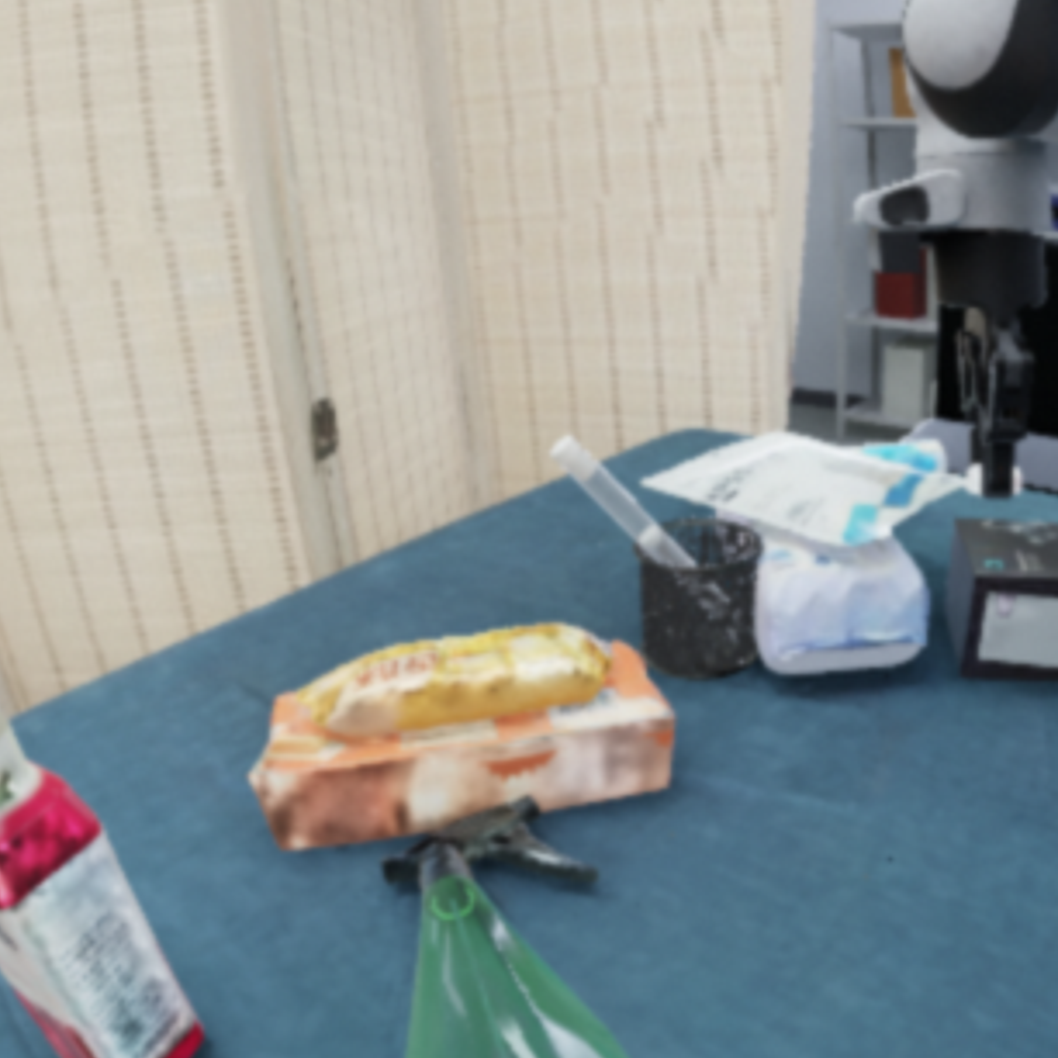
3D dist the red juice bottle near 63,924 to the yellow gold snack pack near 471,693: 24.5 cm
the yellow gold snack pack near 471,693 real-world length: 17.8 cm
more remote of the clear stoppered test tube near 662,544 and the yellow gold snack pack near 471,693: the clear stoppered test tube
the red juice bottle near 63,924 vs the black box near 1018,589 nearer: the red juice bottle
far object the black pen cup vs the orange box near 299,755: the black pen cup
